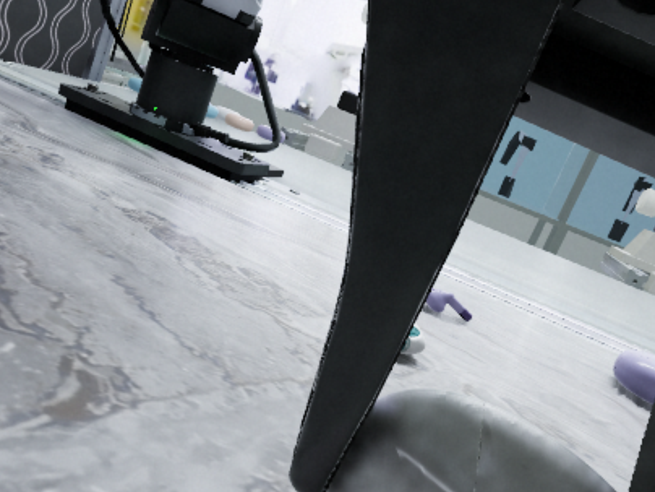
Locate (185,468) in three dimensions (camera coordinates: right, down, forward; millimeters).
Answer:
(-31, 49, 128)

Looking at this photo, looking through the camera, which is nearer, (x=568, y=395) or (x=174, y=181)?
(x=568, y=395)

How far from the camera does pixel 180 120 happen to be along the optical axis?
0.51m

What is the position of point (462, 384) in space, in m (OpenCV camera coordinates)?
(0.056, 0.057, 0.242)

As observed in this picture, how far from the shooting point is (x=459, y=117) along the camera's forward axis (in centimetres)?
6.1

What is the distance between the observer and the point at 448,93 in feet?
0.20

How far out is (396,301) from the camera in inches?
2.71

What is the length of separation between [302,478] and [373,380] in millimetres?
18

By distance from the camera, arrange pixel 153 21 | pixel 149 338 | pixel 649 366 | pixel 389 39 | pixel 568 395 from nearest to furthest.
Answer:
pixel 389 39 → pixel 149 338 → pixel 568 395 → pixel 649 366 → pixel 153 21

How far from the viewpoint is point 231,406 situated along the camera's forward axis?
0.521ft

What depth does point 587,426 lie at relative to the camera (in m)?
0.25

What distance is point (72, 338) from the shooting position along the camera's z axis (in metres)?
0.16

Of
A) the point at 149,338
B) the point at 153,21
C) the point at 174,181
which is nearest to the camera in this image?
the point at 149,338

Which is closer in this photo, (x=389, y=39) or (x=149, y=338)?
(x=389, y=39)

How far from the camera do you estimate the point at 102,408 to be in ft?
0.45

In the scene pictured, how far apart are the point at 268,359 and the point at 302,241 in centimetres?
18.7

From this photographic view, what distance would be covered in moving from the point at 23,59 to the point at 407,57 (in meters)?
0.82

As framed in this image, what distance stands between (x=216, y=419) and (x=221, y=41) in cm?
40.3

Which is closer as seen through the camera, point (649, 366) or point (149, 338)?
point (149, 338)

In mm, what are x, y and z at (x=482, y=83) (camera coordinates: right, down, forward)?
(16, -17, 60)

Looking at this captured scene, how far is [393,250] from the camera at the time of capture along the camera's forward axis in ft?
0.22

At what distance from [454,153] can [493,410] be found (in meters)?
0.05

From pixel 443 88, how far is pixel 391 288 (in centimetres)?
2.3
